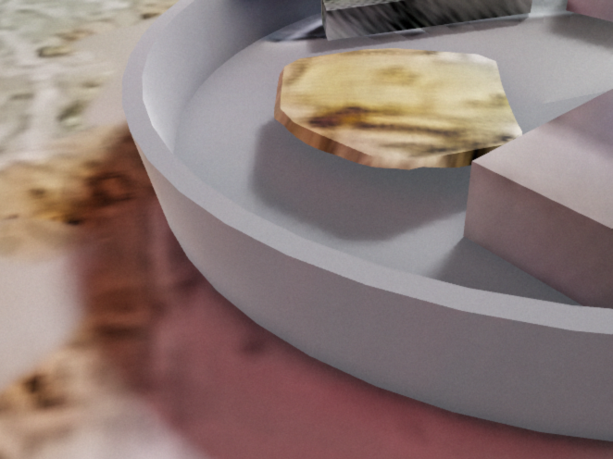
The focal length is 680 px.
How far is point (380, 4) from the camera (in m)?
0.18
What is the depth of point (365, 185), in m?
0.13
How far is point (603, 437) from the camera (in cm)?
8.6
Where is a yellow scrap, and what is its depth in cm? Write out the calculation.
Position in the image: (406, 107)
Edge pixels: (275, 101), (513, 116)
Span in the image = sqrt((513 - 275)^2 + (116 - 101)^2) = 238 px
True span ≈ 4.6 cm
Distance from the camera = focal length * true span / span in the image = 680 * 4.6 / 238 = 13.1 cm
